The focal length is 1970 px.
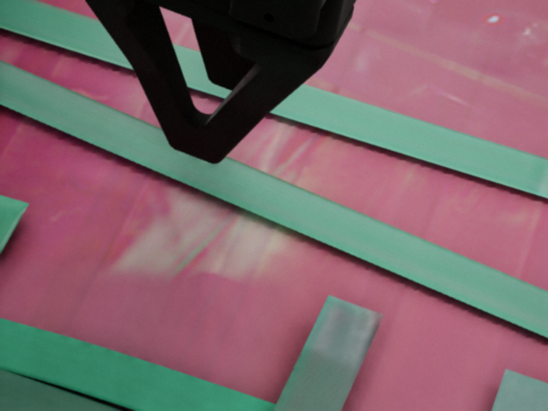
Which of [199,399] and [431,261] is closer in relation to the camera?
[199,399]

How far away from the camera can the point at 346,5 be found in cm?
46.3

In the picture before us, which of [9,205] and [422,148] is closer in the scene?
[9,205]

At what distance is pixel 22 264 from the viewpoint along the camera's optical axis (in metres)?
0.525

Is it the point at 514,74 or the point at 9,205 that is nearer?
the point at 9,205

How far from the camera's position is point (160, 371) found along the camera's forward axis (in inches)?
19.73

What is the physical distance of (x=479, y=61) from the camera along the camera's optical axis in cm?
60.1

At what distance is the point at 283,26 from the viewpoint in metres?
0.434

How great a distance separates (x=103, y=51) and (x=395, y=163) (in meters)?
0.092

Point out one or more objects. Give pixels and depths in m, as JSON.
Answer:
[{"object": "green strip", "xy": [492, 293], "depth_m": 0.539}]

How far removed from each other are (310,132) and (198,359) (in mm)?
90

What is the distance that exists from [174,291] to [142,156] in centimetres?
4.7

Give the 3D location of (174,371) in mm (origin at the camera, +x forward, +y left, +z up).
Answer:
(502, 25, -42)

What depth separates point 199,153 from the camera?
525mm

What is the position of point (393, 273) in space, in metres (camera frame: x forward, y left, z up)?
(0.541, -0.033, -0.019)

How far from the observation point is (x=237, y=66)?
54.0cm

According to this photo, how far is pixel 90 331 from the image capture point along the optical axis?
0.514 m

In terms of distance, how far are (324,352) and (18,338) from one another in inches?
3.10
